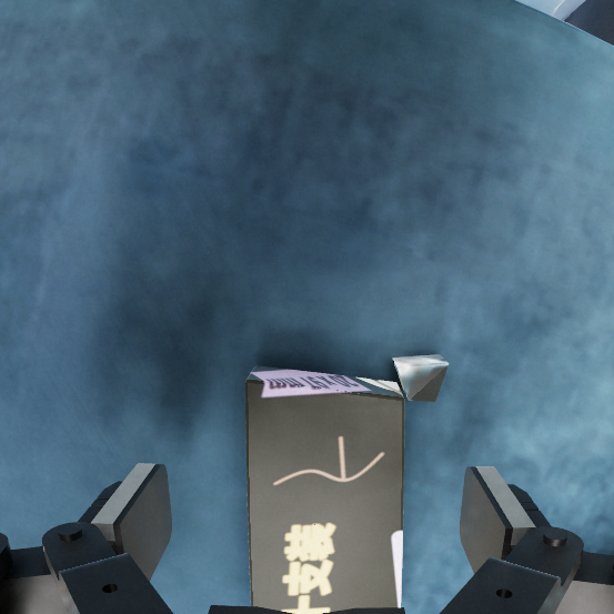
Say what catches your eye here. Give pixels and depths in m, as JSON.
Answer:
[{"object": "small black box", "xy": [333, 532], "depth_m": 0.157}]

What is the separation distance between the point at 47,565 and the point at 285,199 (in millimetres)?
115

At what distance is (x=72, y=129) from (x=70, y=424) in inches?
3.69

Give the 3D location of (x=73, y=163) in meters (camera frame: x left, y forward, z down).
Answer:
(0.071, 0.169, -0.046)

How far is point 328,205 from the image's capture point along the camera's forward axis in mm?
168

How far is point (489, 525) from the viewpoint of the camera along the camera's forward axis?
0.385 ft

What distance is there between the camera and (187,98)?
0.17 m

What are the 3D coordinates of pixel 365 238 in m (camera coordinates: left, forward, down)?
(-0.017, 0.169, -0.020)

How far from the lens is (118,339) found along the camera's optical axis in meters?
0.17

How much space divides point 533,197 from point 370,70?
0.196ft

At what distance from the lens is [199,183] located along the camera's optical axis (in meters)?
0.17

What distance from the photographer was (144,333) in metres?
0.17

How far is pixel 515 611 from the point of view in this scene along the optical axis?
69mm

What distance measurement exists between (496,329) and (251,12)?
120 millimetres

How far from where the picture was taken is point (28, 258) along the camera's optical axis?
6.81 inches
